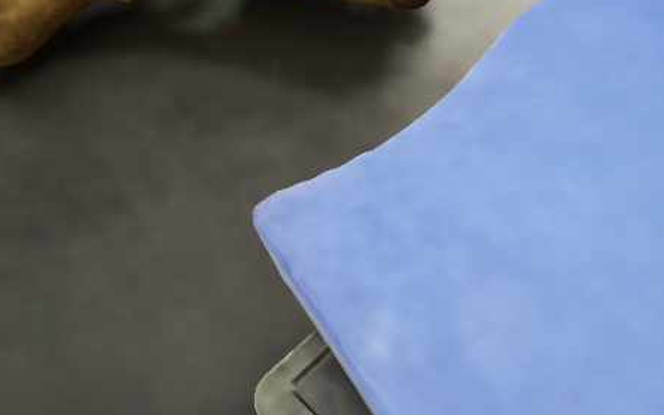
the spot at pixel (308, 2) depth from viewpoint:
24 centimeters
depth to the spot at pixel (445, 286):
9 centimeters
the spot at pixel (273, 145) z-depth:
19 centimeters
the spot at pixel (457, 330) ↔ the spot at pixel (273, 145) distance:
12 centimeters
camera depth of the spot at pixel (97, 272):
17 centimeters
the spot at pixel (457, 330) z distance from camera:
8 centimeters
